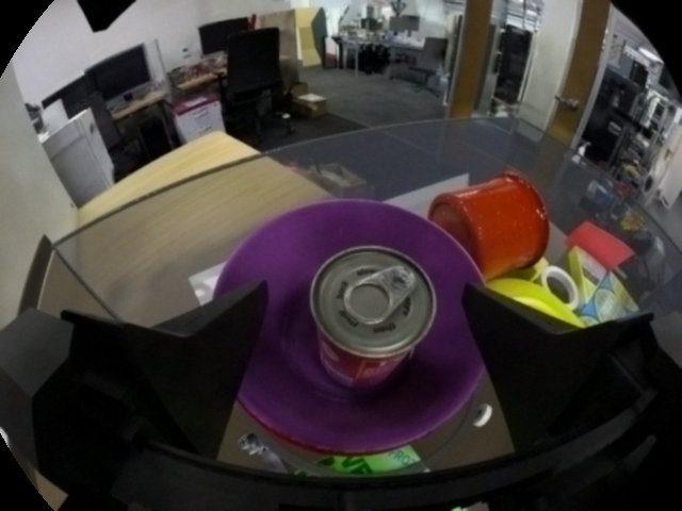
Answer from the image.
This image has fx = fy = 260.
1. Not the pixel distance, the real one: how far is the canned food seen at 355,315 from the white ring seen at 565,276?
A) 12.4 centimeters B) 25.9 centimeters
B) 25.9 centimeters
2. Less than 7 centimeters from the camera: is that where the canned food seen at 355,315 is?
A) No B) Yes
A) No
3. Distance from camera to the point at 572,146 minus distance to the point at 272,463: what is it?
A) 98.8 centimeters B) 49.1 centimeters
A) 98.8 centimeters
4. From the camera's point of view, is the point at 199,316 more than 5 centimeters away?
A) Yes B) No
A) Yes
